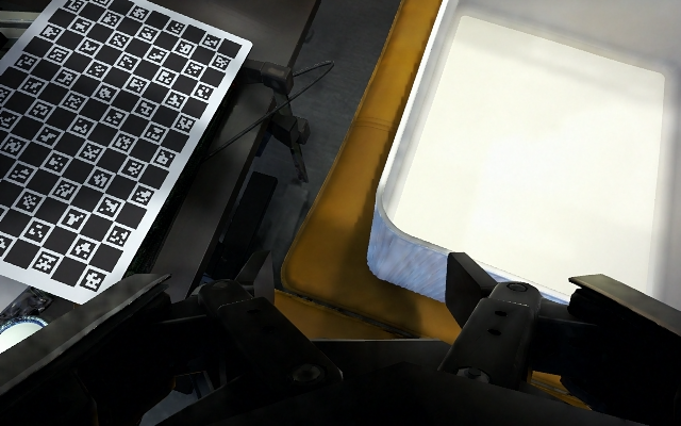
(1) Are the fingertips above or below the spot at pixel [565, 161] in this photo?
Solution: The fingertips appear below the spot at pixel [565, 161] in the photo.
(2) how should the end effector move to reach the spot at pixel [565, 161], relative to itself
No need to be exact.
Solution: Head 0.23 m right, 0.02 m up and 0.28 m forward.
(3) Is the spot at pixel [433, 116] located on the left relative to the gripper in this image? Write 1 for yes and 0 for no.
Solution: 0
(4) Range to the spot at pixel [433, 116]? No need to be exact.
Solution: It's about 0.45 m away.
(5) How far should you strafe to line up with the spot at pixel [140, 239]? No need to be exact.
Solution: Estimate: 0.18 m left.
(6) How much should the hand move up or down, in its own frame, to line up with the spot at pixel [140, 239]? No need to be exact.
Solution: The gripper's vertical error to the spot at pixel [140, 239], expressed in its own frame, is 0.04 m down.
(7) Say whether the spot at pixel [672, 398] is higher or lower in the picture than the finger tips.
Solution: In the picture, the spot at pixel [672, 398] appears lower than the finger tips.
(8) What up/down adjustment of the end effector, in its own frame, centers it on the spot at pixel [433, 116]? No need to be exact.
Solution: It's 0.07 m up.
